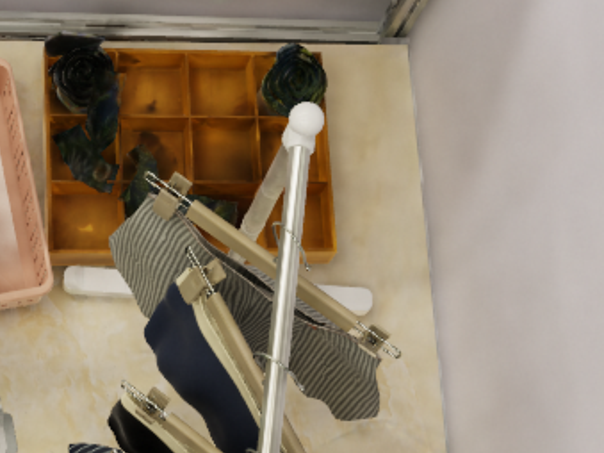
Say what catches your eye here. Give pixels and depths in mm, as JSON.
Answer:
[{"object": "hanger", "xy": [220, 230], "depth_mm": 1530}, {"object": "white clothes rack", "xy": [296, 164], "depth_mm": 1479}]

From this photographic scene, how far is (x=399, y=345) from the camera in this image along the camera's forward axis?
6.630 feet

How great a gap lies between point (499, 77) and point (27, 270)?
0.60 m

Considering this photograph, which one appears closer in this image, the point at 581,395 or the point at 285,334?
the point at 285,334

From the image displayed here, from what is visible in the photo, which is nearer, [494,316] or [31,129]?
[494,316]

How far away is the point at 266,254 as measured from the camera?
5.004 ft

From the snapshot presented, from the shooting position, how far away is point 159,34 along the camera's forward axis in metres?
2.13

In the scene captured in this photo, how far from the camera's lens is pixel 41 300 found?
6.387 feet

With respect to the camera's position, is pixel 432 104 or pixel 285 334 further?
pixel 432 104

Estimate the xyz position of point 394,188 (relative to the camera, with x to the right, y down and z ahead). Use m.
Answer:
(0.117, -0.048, 2.086)

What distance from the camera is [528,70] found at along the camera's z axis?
173.3cm

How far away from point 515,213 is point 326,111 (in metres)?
0.41

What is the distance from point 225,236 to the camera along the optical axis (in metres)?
1.53

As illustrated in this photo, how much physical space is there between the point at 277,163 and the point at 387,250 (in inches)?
20.03

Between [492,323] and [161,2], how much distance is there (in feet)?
2.04

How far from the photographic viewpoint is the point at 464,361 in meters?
1.95

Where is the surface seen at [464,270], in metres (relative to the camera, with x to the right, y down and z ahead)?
(0.191, 0.051, 1.945)

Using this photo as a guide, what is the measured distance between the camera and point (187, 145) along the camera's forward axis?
2.01 meters
